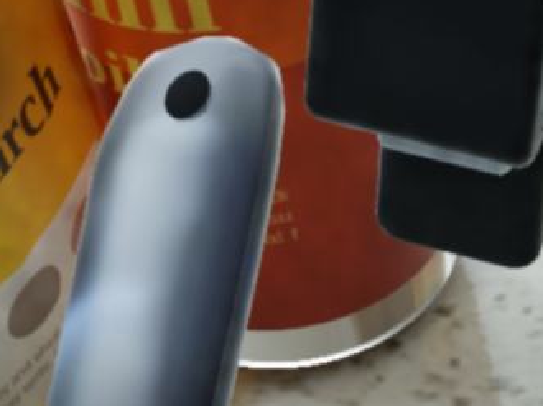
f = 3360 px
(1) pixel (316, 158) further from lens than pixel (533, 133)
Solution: Yes.
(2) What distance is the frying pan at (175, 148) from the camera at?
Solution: 20.1in.
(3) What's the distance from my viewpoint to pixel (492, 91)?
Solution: 14.7in.
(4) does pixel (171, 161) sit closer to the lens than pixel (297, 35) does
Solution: Yes.
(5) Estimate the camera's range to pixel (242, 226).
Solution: 19.8in.
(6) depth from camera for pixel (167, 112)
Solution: 20.3in.
